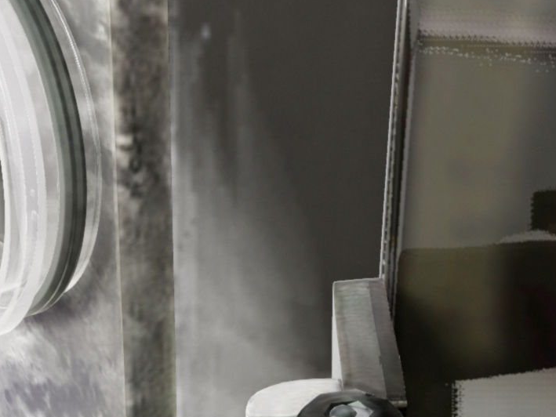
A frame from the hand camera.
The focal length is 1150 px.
Q1. Could you estimate how far the spot at pixel <314, 212> is from the camera?
(1) 10 in (2) 2 in (3) 5 in
A1. (1) 10 in

Q2. Estimate how far from the lens the spot at pixel <103, 410> is.
(1) 6 in (2) 10 in
A2. (2) 10 in

Q3. What's the camera's distance to the spot at pixel <251, 225>?
(1) 10 in (2) 5 in (3) 19 in
A3. (1) 10 in

Q4. Compute the depth of the spot at pixel <185, 5> in camera coordinates.
(1) 35 in (2) 18 in (3) 4 in (4) 9 in
A4. (4) 9 in

Q5. From where this photo was taken, how far away is the spot at pixel <332, 146>?
(1) 20 in (2) 10 in
A5. (2) 10 in

Q6. What depth would a depth sensor at the camera report for the spot at pixel <314, 216>?
(1) 10 in (2) 6 in
A6. (1) 10 in

